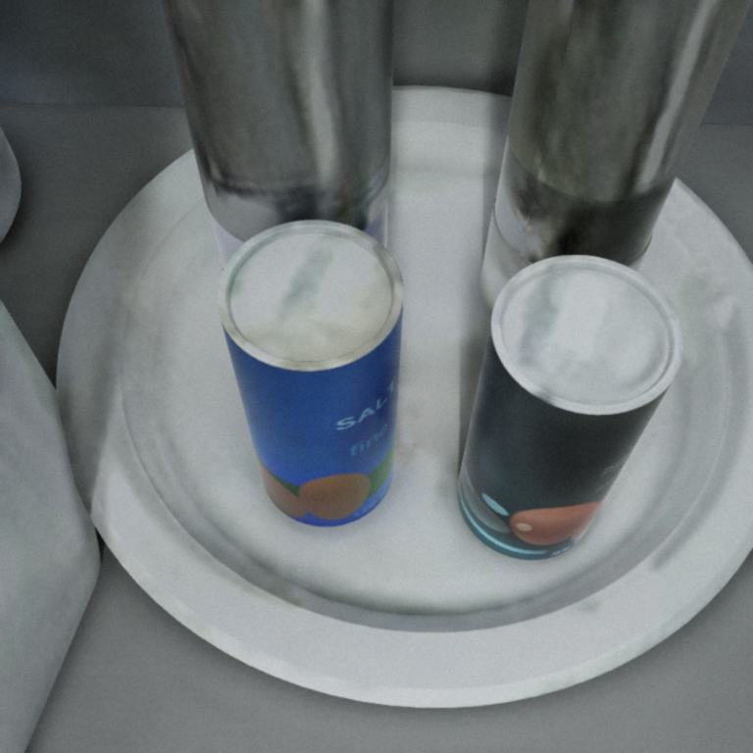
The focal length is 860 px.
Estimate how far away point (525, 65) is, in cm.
21.7
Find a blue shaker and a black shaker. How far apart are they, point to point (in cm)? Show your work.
Blue shaker: at (281, 312), depth ≈ 19.0 cm
Black shaker: at (592, 330), depth ≈ 18.8 cm
Difference in the image plane ≈ 6.8 cm
Depth difference = 19.0 - 18.8 = 0.2 cm
Straight-line distance = √(difference in the image plane² + depth difference²) = √(6.8² + 0.2²) = 6.8 cm
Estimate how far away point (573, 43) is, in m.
0.196
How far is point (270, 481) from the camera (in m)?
0.243
